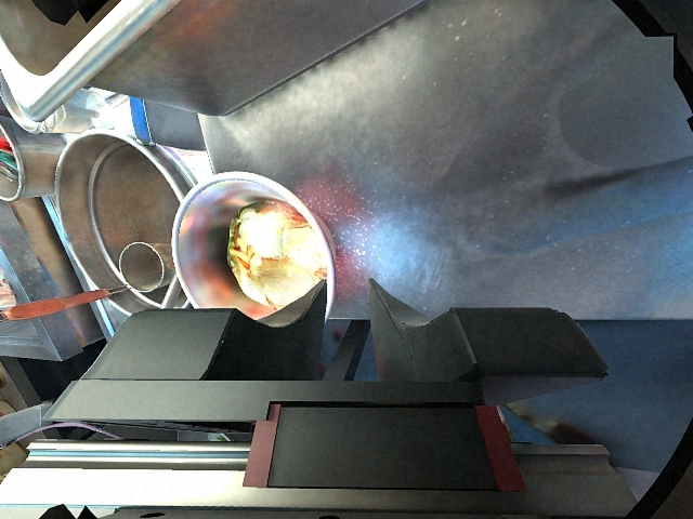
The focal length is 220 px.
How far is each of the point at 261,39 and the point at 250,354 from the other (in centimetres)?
21.4

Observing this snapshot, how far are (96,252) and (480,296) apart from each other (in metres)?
0.88

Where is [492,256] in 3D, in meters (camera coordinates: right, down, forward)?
(0.144, -0.003, 0.215)

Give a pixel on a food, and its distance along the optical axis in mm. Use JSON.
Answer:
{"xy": [263, 237], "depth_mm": 205}

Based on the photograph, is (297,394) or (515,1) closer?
(297,394)

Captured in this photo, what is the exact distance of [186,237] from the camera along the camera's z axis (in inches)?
8.32

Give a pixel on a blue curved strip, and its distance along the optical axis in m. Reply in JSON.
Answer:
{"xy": [135, 112], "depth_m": 0.390}

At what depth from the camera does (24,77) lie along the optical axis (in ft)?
0.45

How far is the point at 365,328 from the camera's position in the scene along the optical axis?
0.72 metres

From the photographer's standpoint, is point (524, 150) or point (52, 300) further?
point (52, 300)

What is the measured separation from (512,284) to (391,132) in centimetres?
19.3

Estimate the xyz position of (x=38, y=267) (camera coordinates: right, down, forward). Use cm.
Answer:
(-79.9, 2.1, 56.4)

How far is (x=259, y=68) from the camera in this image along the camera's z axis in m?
0.18

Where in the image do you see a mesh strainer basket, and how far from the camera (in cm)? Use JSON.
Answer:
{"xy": [134, 273], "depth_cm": 61.4}

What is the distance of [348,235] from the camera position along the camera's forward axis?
0.825 ft

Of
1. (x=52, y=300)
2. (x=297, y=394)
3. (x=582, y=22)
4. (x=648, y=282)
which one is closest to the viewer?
(x=297, y=394)

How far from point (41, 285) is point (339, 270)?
2.763ft

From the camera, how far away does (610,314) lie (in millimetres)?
199

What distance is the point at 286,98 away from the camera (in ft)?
0.77

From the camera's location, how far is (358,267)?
0.26 metres
